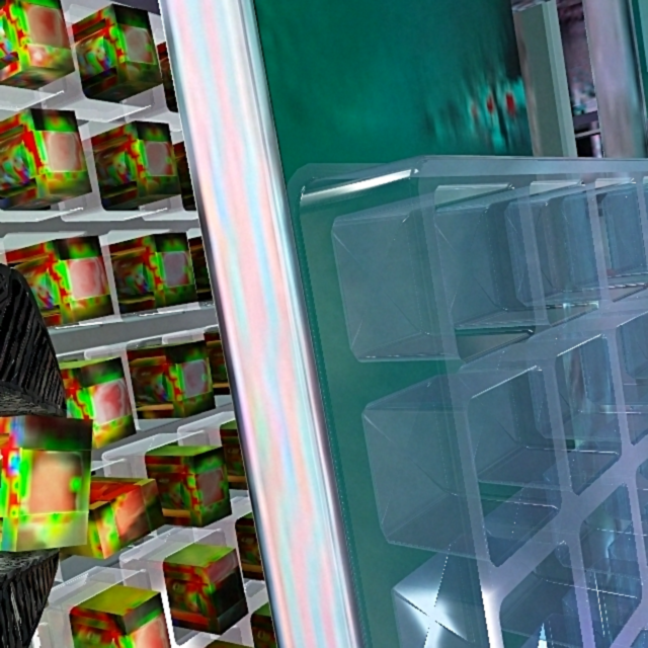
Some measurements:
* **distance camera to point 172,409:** 317 millimetres
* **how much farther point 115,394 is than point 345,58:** 75 millimetres
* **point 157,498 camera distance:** 296 millimetres
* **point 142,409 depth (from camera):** 332 millimetres
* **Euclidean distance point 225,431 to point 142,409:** 50 millimetres
